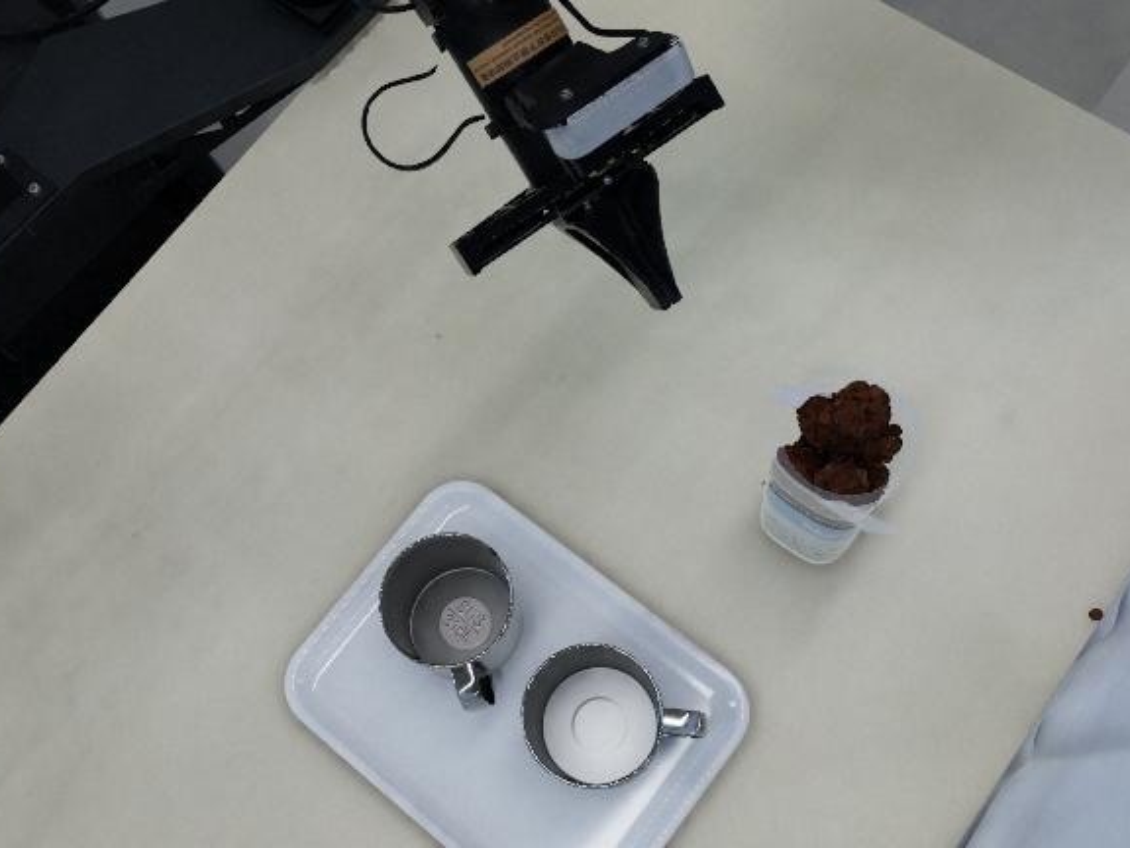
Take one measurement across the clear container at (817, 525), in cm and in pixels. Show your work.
True size ≈ 7.6 cm
Opposite edges: (767, 458), (910, 471)
Size in the image = sqrt((910 - 767)^2 + (471 - 458)^2) = 144 px
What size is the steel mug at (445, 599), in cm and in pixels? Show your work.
True size ≈ 10.2 cm
Opposite edges: (396, 556), (511, 657)
Size in the image = sqrt((511 - 396)^2 + (657 - 556)^2) = 153 px
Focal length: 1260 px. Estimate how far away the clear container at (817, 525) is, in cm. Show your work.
Distance from the camera = focal length * true size / size in the image = 1260 * 7.6 / 144 = 66.5 cm
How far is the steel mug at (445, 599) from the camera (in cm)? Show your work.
Distance from the camera = focal length * true size / size in the image = 1260 * 10.2 / 153 = 84.0 cm
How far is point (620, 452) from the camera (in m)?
0.869
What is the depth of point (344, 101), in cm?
98.8
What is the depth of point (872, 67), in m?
0.952
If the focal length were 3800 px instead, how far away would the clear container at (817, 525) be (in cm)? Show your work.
Distance from the camera = focal length * true size / size in the image = 3800 * 7.6 / 144 = 200.6 cm
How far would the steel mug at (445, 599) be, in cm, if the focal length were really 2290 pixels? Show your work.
Distance from the camera = focal length * true size / size in the image = 2290 * 10.2 / 153 = 152.7 cm
